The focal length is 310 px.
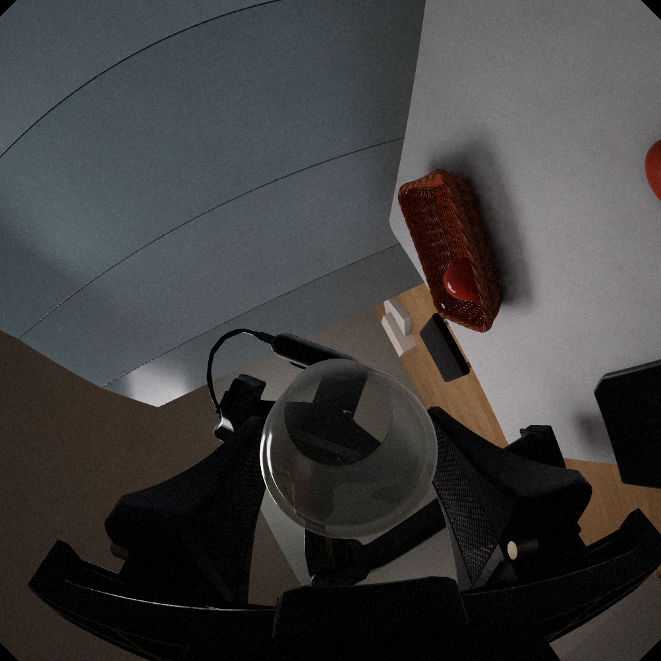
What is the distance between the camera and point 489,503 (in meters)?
0.06

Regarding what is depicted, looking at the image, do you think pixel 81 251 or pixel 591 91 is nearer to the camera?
pixel 591 91

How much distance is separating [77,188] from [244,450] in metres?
0.64

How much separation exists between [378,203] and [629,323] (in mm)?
723

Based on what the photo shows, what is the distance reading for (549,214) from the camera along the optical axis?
319mm

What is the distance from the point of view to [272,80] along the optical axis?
0.44 meters

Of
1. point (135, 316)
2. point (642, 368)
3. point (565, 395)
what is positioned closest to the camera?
point (642, 368)

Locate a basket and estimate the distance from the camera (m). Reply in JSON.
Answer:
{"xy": [454, 223], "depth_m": 0.536}

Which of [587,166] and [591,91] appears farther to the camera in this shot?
[587,166]

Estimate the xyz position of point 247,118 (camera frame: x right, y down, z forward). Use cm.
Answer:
(-15.8, -40.4, 48.9)

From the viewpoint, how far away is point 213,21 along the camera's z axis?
0.29m

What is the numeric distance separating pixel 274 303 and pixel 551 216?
33.39 inches

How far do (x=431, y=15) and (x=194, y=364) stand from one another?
1.23 m

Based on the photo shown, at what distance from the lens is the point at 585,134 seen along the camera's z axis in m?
0.20

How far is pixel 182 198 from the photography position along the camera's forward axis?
58.0cm

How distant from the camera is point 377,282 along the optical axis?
120.0 centimetres

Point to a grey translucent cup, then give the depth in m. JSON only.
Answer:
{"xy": [347, 444], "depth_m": 0.087}

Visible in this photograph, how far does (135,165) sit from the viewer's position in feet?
1.49

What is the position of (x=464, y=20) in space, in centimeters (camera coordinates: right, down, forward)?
(17.4, -40.2, 23.4)

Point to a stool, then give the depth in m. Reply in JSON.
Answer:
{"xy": [455, 365], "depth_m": 1.599}
